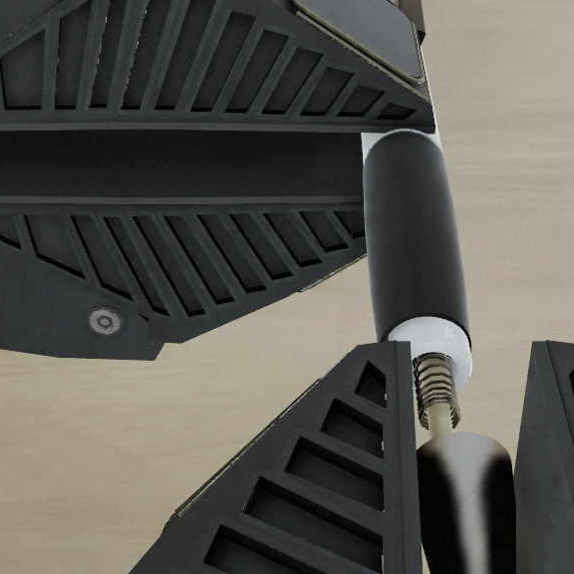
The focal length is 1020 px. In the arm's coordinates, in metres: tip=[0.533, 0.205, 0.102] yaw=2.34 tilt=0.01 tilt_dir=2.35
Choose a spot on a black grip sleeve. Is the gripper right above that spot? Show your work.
Black grip sleeve: at (397, 186)
Going straight down, the gripper lands at: (452, 406)
Offset right in the image ≈ -0.004 m
Offset up in the image ≈ 0.005 m
Image right, in the arm's axes = (cos(yaw), sin(yaw)) = (cos(2.34), sin(2.34)) = (-0.696, 0.718)
Image up, in the arm's axes = (-sin(yaw), cos(yaw)) = (-0.718, -0.696)
Move = offset right · image right + offset up · image up = -0.004 · (-0.696, 0.718) + 0.005 · (-0.718, -0.696) = (-0.001, -0.006) m
Goal = tip + move = (0.533, 0.205) + (-0.001, -0.006) = (0.532, 0.199) m
Length of the move = √((-0.001)² + (-0.006)²) = 0.006 m
Lined up (within 0.02 m)? 0.006 < 0.02, so yes
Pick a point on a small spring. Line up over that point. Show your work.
Small spring: at (422, 402)
Going straight down, the gripper lands at: (452, 406)
Offset right in the image ≈ -0.003 m
Offset up in the image ≈ 0.000 m
Image right, in the arm's axes = (cos(yaw), sin(yaw)) = (cos(2.34), sin(2.34)) = (-0.696, 0.718)
Image up, in the arm's axes = (-sin(yaw), cos(yaw)) = (-0.718, -0.696)
Move = offset right · image right + offset up · image up = -0.003 · (-0.696, 0.718) + 0.000 · (-0.718, -0.696) = (0.002, -0.002) m
Goal = tip + move = (0.533, 0.205) + (0.002, -0.002) = (0.535, 0.203) m
Length of the move = √(0.002² + (-0.002)²) = 0.003 m
Lined up to begin with (within 0.02 m)? 0.003 < 0.02, so yes
